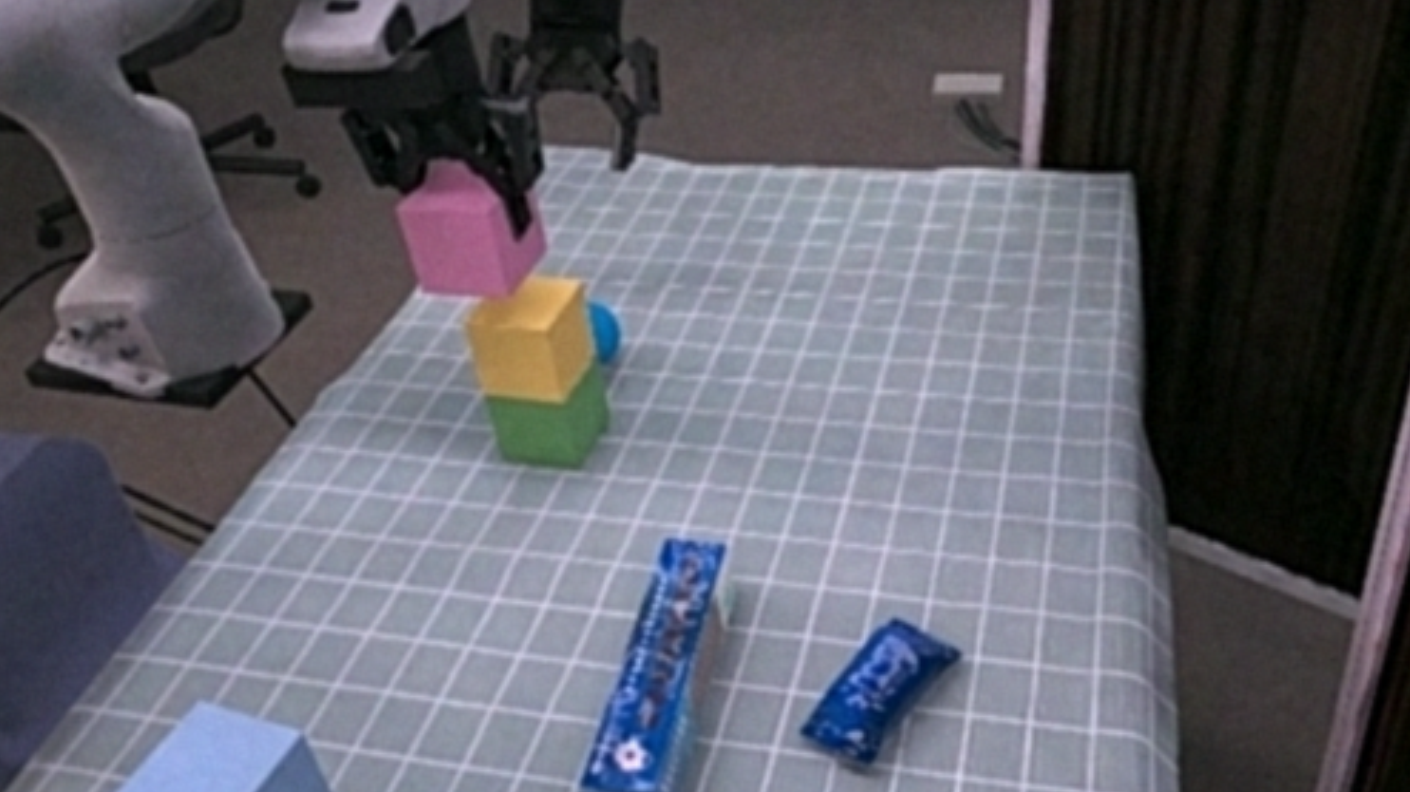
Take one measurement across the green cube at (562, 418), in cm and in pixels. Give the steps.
True span ~ 9.9 cm
Opposite edges: (495, 438), (609, 405)
Apparent span = sqrt((609 - 495)**2 + (438 - 405)**2) = 119 px
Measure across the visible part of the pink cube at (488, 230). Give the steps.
True span ~ 10.1 cm
Opposite edges: (404, 230), (544, 230)
Apparent span = 544 - 404 = 140 px
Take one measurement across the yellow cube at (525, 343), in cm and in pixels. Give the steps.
True span ~ 9.6 cm
Opposite edges: (473, 354), (591, 331)
Apparent span = sqrt((591 - 473)**2 + (354 - 331)**2) = 120 px
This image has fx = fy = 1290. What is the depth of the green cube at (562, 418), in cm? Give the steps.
Depth = focal length * true span / apparent span = 1290 * 9.9 / 119 = 107.3 cm
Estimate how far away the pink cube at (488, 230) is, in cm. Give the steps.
Depth = focal length * true span / apparent span = 1290 * 10.1 / 140 = 93.1 cm
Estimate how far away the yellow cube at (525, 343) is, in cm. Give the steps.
Depth = focal length * true span / apparent span = 1290 * 9.6 / 120 = 103.2 cm
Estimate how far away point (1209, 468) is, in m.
1.565
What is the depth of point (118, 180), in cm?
107.4
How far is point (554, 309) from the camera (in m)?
0.990
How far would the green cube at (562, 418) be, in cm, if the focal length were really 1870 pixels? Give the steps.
Depth = focal length * true span / apparent span = 1870 * 9.9 / 119 = 155.6 cm
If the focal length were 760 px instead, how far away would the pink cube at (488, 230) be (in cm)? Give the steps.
Depth = focal length * true span / apparent span = 760 * 10.1 / 140 = 54.8 cm
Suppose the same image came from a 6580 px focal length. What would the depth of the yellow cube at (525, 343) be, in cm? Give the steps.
Depth = focal length * true span / apparent span = 6580 * 9.6 / 120 = 526.4 cm
